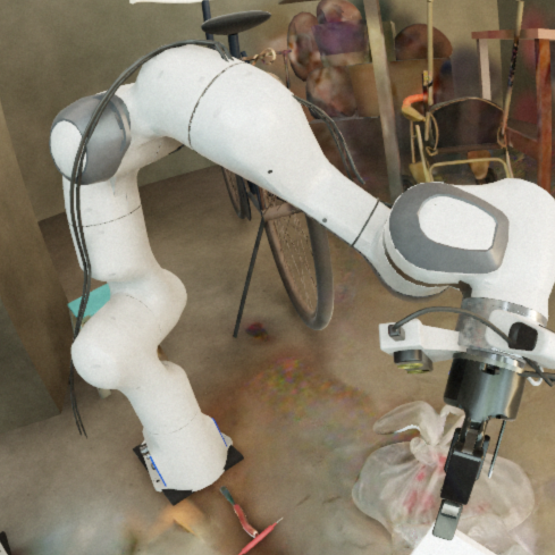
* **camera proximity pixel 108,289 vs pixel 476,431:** pixel 476,431
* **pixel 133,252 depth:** 67 cm
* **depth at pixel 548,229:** 40 cm
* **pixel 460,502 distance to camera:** 37 cm
